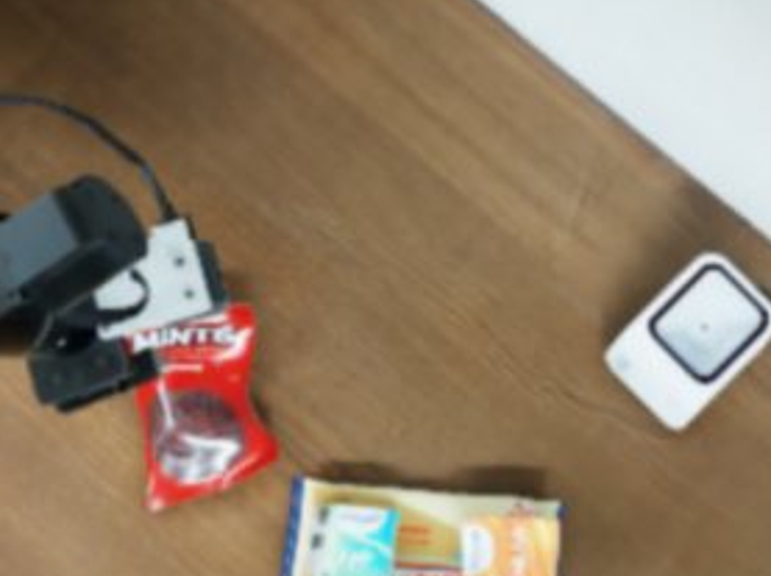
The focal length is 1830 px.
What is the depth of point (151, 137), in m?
1.526
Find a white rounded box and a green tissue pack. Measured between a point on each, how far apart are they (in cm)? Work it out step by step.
White rounded box: pixel (708, 293), depth ≈ 151.0 cm
Green tissue pack: pixel (371, 538), depth ≈ 139.4 cm
Difference in the image plane ≈ 31.7 cm
Depth difference = 151.0 - 139.4 = 11.6 cm
Distance = √(difference in the image plane² + depth difference²) = √(31.7² + 11.6²) = 33.8 cm
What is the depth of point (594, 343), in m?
1.538
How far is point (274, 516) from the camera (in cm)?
144.0
